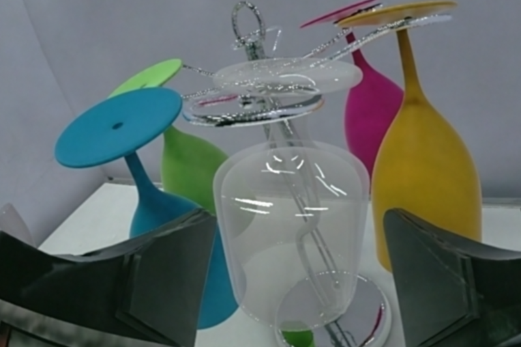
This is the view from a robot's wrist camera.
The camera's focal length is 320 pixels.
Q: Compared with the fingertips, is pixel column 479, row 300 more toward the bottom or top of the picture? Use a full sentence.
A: Pixel column 479, row 300 is closer to the bottom edge than the fingertips.
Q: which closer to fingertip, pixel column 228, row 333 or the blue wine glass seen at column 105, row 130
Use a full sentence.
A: Given pixel column 228, row 333 and the blue wine glass seen at column 105, row 130, the closer one to the gripper is the blue wine glass seen at column 105, row 130.
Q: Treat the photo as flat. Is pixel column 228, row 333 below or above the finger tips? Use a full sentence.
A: In the photo, pixel column 228, row 333 is below the finger tips.
